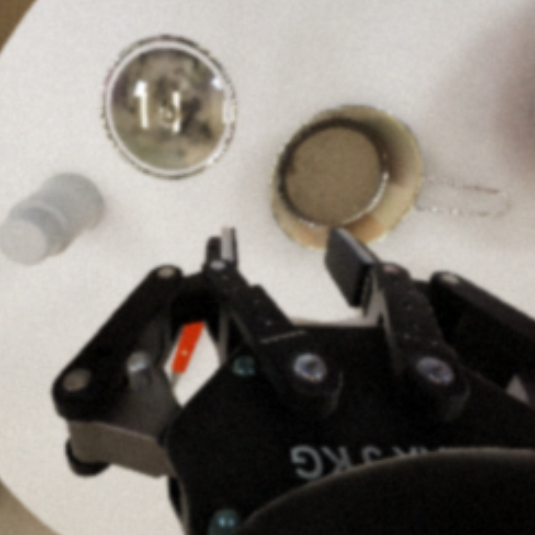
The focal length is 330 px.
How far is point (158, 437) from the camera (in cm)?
6.9
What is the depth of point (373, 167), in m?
0.238
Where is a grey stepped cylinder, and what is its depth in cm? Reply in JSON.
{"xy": [49, 231], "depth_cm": 18.5}
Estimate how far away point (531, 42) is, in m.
0.210
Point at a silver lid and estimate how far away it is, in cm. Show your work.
Pixel: (152, 121)
Edges: (168, 48), (168, 170)
Apparent size = 170 - 48 = 122 px
Real size: about 7.7 cm
Depth = focal length * real size / apparent size = 330 * 7.7 / 122 = 20.8 cm
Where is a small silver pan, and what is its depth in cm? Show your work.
Pixel: (343, 183)
Edges: (367, 105), (396, 229)
Apparent size = sqrt((396 - 367)^2 + (229 - 105)^2) = 127 px
Real size: about 8.6 cm
Depth = focal length * real size / apparent size = 330 * 8.6 / 127 = 22.3 cm
